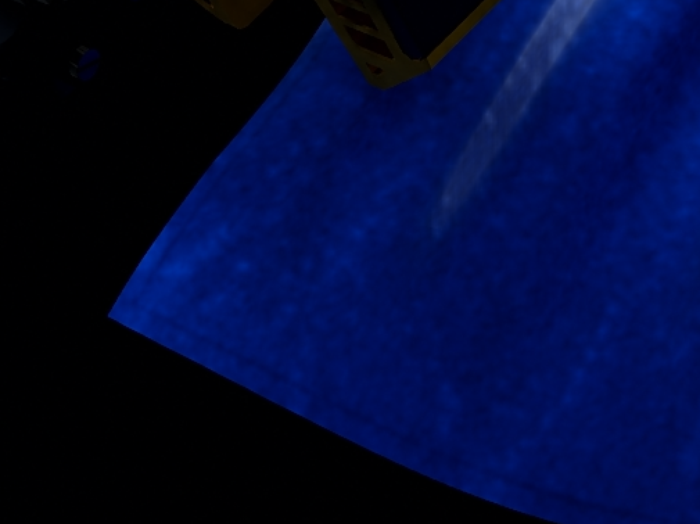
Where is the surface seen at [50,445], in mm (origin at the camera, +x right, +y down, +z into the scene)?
(-64, 39, 553)

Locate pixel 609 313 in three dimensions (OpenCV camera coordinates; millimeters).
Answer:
(53, 11, 524)

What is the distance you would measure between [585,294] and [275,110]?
90mm

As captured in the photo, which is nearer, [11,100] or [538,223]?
[538,223]

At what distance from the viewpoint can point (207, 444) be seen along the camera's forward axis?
0.541m

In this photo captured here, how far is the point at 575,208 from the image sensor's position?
534 mm

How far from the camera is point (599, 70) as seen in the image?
0.546 m

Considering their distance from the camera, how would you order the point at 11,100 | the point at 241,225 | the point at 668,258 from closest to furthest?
the point at 668,258 < the point at 241,225 < the point at 11,100

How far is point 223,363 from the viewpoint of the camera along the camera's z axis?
0.548 m

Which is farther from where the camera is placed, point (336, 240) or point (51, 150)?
point (51, 150)

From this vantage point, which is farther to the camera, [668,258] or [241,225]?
[241,225]

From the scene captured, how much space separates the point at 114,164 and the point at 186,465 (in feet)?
0.261

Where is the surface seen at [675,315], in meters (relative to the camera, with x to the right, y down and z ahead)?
(0.065, 0.011, 0.517)

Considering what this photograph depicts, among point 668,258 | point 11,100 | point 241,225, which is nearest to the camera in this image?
point 668,258

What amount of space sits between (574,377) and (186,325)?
0.088 metres

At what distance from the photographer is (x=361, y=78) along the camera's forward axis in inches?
22.44

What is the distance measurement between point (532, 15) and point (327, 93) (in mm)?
48

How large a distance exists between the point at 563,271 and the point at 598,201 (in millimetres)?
17

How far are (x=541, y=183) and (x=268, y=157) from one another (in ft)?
0.214

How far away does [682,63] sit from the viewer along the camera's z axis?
546 mm

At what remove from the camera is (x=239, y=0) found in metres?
0.577

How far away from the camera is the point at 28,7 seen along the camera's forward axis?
463 millimetres

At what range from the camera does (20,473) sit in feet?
1.810
